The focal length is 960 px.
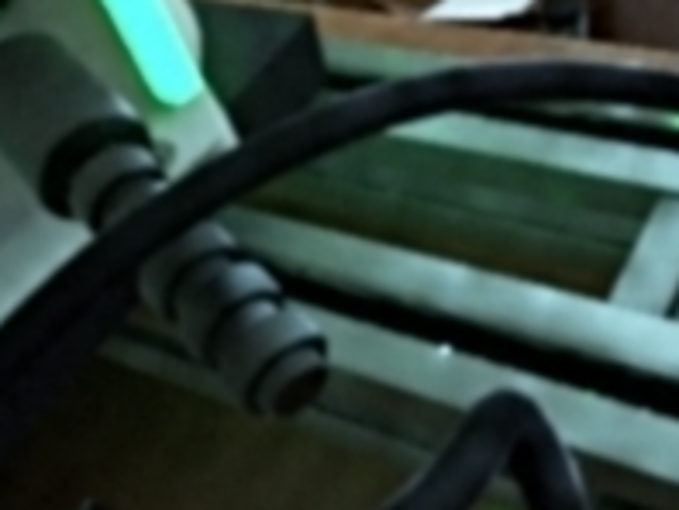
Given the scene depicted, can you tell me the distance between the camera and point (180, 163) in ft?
0.75

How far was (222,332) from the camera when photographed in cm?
12.9

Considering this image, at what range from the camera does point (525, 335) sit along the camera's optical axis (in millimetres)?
207

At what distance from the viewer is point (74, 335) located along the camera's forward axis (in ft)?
0.72

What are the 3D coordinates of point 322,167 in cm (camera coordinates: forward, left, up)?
(30.3, 0.5, 2.7)

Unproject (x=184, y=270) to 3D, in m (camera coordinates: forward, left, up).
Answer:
(0.133, 0.021, -0.002)

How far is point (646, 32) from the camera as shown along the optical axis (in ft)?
2.73

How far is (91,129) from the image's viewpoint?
0.15 m

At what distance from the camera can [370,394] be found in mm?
210

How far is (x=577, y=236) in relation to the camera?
10.07 inches

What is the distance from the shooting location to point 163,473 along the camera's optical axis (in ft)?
0.80

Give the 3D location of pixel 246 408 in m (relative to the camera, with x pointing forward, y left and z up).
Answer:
(0.126, 0.012, -0.021)
